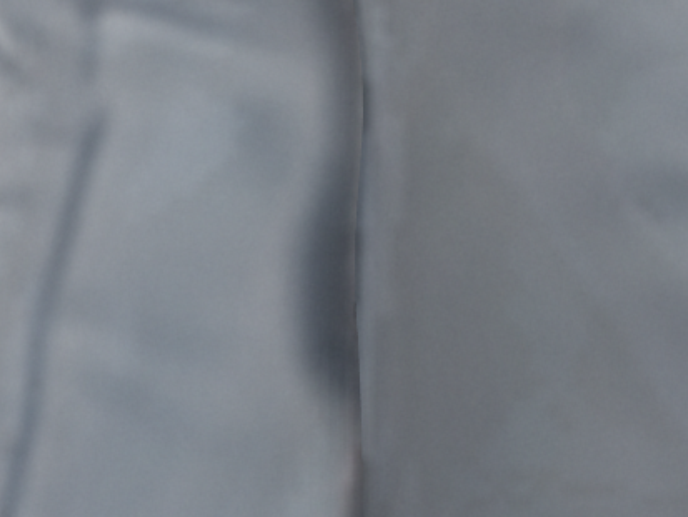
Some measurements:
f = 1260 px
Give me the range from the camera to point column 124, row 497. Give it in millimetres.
272

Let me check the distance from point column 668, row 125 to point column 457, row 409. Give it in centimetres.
7.1

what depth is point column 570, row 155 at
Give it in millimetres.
270

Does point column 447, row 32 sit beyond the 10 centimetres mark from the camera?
Yes

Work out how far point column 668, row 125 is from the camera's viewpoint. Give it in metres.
0.252

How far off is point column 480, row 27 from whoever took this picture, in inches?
11.9

